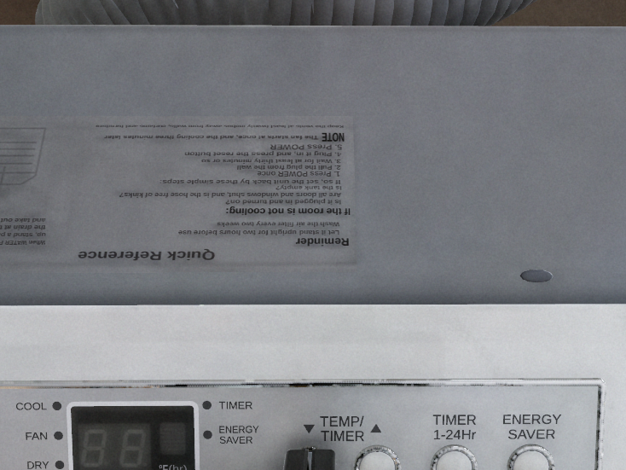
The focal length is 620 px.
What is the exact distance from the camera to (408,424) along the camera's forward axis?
0.678 feet

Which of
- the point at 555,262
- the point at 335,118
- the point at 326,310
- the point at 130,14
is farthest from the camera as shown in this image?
the point at 130,14

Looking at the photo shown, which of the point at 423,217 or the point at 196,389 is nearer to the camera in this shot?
the point at 196,389

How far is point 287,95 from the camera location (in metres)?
0.253

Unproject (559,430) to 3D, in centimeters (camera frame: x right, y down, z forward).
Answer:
(8.2, 6.4, 20.7)

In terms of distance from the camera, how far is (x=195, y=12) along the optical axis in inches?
17.06

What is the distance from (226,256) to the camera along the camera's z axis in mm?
226

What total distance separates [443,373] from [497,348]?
19 mm

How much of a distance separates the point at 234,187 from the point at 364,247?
0.055 m

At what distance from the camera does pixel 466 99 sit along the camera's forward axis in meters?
0.252

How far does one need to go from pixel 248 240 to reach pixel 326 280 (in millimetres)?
32

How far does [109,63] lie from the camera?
259 mm

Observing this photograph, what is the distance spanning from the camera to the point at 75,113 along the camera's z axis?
0.250 meters

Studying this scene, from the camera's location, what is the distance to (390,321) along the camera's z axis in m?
0.202

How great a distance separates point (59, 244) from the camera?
0.748 feet

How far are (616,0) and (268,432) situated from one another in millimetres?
1108

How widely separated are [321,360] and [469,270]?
6.3 cm

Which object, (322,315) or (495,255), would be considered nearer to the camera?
(322,315)

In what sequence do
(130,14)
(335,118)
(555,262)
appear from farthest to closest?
(130,14) → (335,118) → (555,262)

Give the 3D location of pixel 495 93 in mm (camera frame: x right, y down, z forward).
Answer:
(75, -58, 253)

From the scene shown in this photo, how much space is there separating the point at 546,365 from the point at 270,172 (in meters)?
0.119

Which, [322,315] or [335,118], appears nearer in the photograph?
[322,315]

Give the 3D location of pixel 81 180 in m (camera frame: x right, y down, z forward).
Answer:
(-0.088, -0.021, 0.238)
